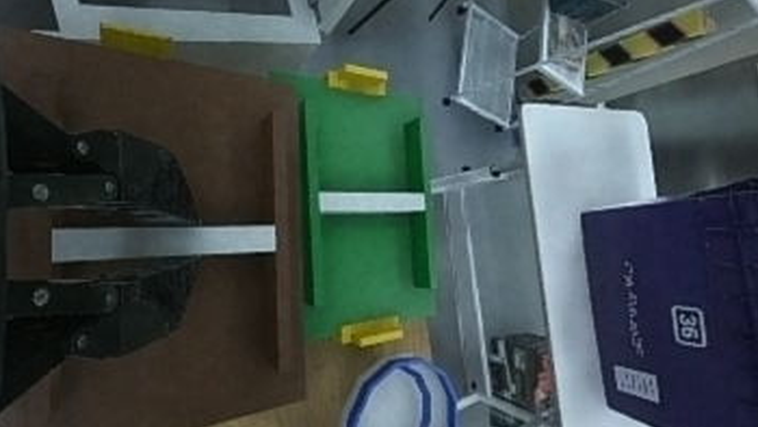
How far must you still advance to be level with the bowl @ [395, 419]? 171 mm.
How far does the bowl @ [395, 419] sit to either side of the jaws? 128 mm right.
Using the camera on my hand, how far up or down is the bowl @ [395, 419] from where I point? 175 mm down.
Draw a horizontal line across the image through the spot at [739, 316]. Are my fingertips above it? Yes.
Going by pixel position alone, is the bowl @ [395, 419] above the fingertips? No.
